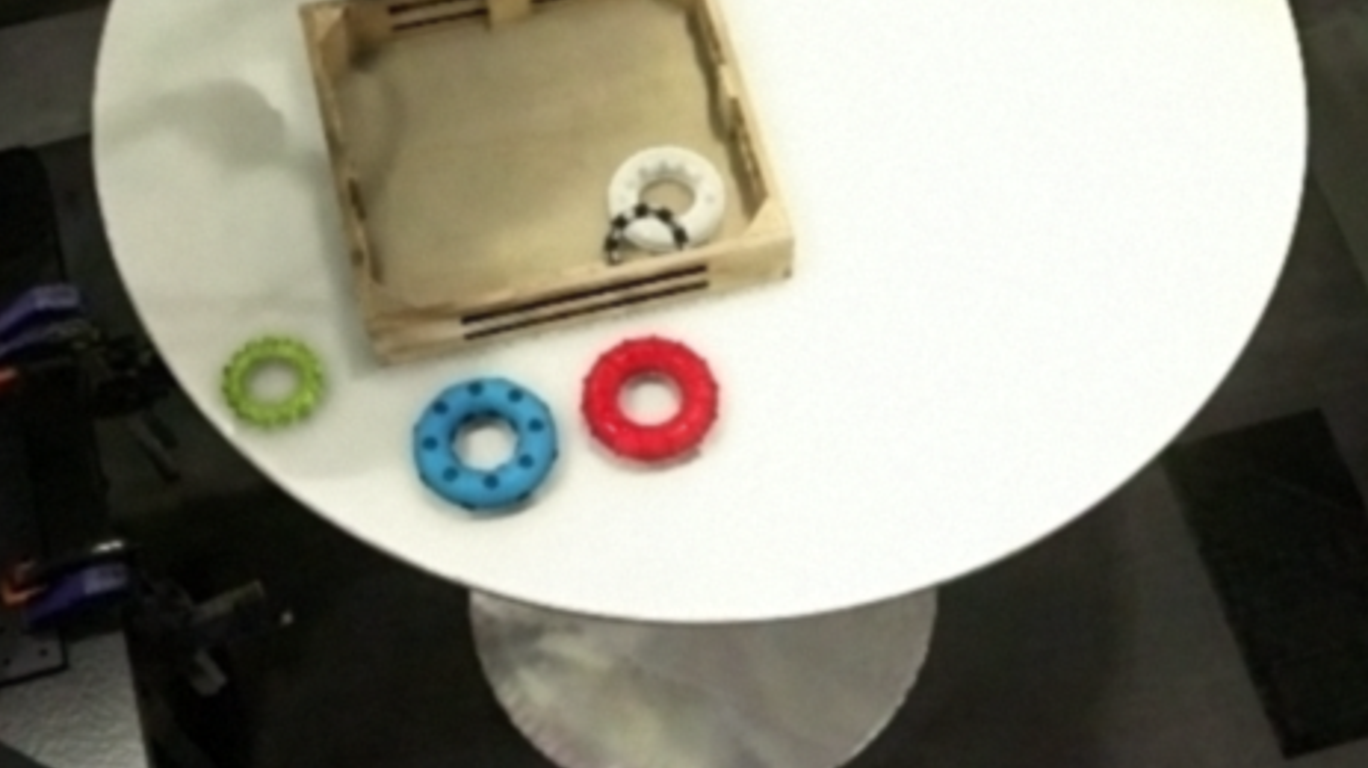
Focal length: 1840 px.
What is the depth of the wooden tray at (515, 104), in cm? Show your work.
Physical size ~ 30.0 cm
Edges: (337, 187), (750, 100)
Size in pixels = sqrt((750 - 337)**2 + (187 - 100)**2) = 422 px
Depth = focal length * physical size / size in pixels = 1840 * 30.0 / 422 = 130.8 cm
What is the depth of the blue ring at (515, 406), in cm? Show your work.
Physical size ~ 9.7 cm
Edges: (413, 444), (558, 444)
Size in pixels = 558 - 413 = 145 px
Depth = focal length * physical size / size in pixels = 1840 * 9.7 / 145 = 123.1 cm
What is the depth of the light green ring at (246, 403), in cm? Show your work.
Physical size ~ 6.8 cm
Edges: (222, 382), (322, 382)
Size in pixels = 322 - 222 = 100 px
Depth = focal length * physical size / size in pixels = 1840 * 6.8 / 100 = 125.1 cm
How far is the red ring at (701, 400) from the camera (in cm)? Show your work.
Physical size ~ 9.3 cm
Edges: (582, 391), (717, 406)
Size in pixels = sqrt((717 - 582)**2 + (406 - 391)**2) = 136 px
Depth = focal length * physical size / size in pixels = 1840 * 9.3 / 136 = 125.8 cm
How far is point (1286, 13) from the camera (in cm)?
142.3
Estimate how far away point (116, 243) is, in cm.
132.2
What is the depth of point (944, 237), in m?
1.33
